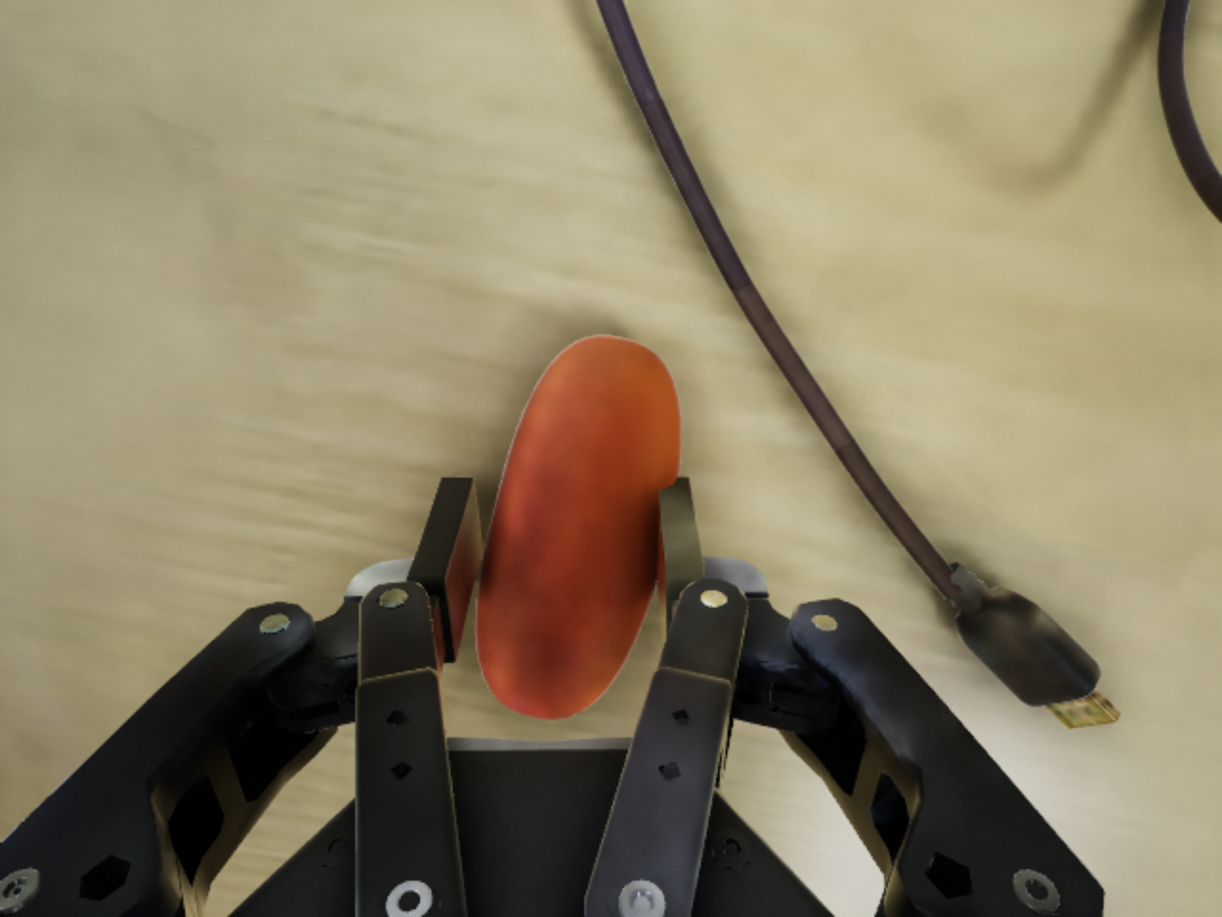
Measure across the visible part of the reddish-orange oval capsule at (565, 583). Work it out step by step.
True size ~ 8.3 cm
Opposite edges: (536, 717), (620, 338)
Size in pixels = sqrt((620 - 536)**2 + (717 - 338)**2) = 388 px
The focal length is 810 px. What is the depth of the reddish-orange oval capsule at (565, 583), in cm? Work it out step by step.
Depth = focal length * true size / size in pixels = 810 * 8.3 / 388 = 17.3 cm
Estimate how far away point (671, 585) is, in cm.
14.8
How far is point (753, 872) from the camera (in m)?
0.101
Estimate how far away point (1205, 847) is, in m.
0.207
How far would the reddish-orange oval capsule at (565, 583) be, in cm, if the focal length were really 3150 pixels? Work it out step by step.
Depth = focal length * true size / size in pixels = 3150 * 8.3 / 388 = 67.4 cm
